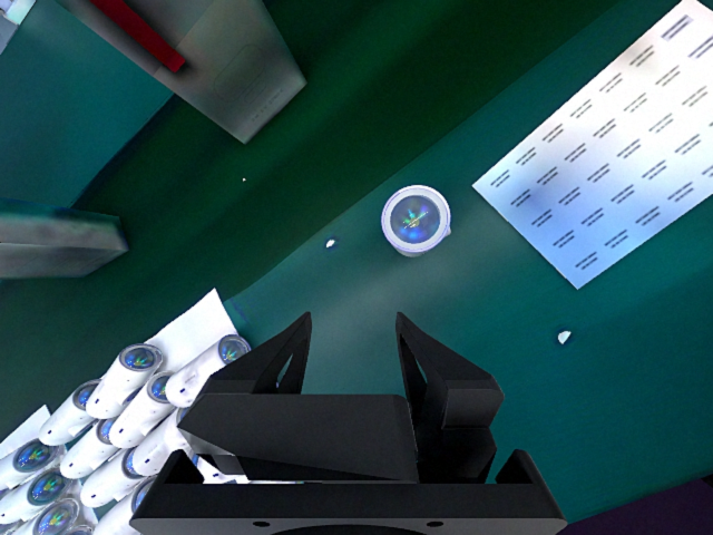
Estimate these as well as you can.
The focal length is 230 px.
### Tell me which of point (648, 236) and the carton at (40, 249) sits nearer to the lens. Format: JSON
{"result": "point (648, 236)"}

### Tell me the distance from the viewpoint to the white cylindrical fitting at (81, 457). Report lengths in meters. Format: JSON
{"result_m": 0.307}

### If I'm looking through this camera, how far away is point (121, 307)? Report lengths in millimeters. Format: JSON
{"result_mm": 357}

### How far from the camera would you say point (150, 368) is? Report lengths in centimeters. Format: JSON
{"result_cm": 31.0}

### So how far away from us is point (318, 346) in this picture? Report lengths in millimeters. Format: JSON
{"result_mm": 281}

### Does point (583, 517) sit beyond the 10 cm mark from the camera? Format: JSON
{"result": true}

